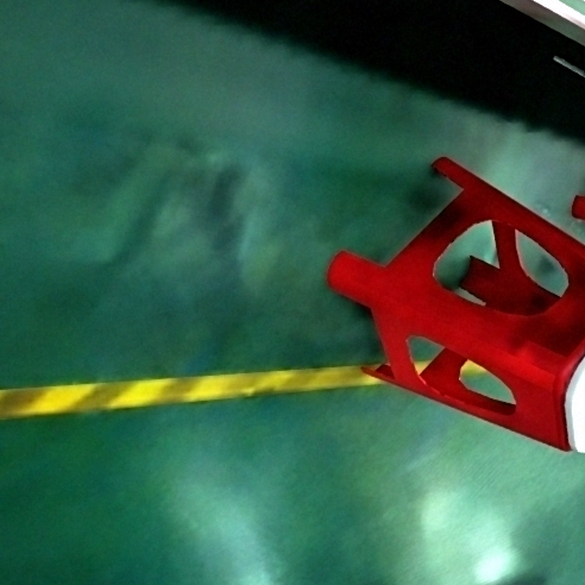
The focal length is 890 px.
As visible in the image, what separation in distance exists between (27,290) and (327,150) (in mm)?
579

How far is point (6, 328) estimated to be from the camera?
4.034 feet

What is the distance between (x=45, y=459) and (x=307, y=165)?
0.65 m

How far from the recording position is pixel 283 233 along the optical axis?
154.4 centimetres

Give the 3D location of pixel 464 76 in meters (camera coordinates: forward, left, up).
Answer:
(1.716, -0.326, 0.409)

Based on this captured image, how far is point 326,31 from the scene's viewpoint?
1.42 meters

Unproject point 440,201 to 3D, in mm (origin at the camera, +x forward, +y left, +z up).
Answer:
(1831, -301, 185)

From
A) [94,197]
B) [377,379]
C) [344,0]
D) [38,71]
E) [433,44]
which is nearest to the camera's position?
[38,71]

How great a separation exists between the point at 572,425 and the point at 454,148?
60.5cm

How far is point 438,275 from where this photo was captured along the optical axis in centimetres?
193.9

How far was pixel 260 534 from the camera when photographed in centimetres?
187.8

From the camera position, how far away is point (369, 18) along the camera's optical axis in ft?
4.85

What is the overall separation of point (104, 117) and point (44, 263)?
21.8 centimetres

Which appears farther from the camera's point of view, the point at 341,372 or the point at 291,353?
the point at 341,372

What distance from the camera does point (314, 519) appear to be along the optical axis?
6.567 feet

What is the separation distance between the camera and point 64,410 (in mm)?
1362

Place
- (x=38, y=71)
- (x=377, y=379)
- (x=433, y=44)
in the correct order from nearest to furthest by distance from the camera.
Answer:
(x=38, y=71) < (x=433, y=44) < (x=377, y=379)

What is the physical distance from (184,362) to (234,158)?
356mm

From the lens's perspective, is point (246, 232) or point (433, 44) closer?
point (246, 232)

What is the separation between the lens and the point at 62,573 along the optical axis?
150.6cm

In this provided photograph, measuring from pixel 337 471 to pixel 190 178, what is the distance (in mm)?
891

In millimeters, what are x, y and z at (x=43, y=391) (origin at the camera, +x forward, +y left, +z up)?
(1318, 373, -149)

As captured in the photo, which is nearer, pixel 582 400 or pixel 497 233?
pixel 582 400
